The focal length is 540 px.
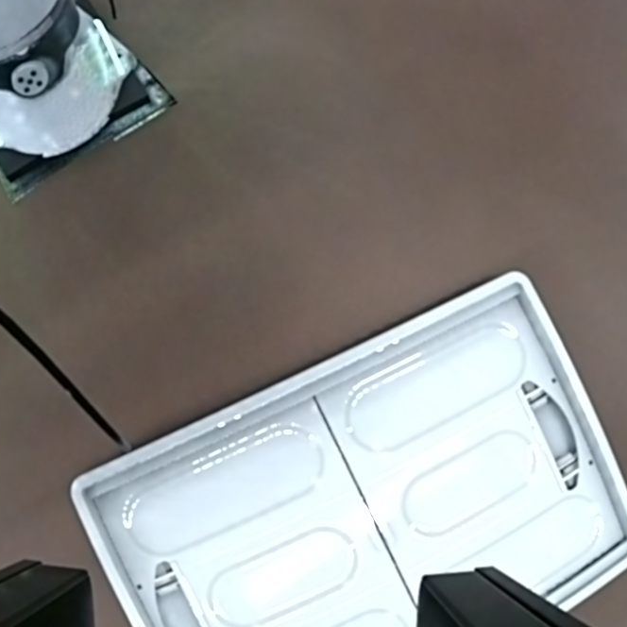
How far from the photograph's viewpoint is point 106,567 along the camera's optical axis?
1.204 feet

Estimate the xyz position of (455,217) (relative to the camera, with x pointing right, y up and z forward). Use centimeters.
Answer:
(13.8, 9.4, 51.5)

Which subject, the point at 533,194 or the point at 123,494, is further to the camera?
the point at 533,194

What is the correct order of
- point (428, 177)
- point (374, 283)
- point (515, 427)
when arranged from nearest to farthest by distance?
point (515, 427)
point (374, 283)
point (428, 177)

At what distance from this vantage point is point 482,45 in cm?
57.7

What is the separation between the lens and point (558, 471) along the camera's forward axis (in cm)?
42.4

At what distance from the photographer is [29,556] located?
410mm

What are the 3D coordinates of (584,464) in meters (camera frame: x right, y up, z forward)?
(0.241, -0.129, 0.428)

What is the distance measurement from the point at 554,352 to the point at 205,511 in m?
0.319

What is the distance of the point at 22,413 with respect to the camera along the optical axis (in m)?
0.444

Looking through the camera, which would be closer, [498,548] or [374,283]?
[498,548]

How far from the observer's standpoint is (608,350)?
1.609ft

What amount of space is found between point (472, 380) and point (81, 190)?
41.1cm

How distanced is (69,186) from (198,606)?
413 mm

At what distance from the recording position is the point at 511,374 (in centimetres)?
44.7

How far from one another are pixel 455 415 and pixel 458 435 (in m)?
0.017

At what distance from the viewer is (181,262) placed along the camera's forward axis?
0.488 meters
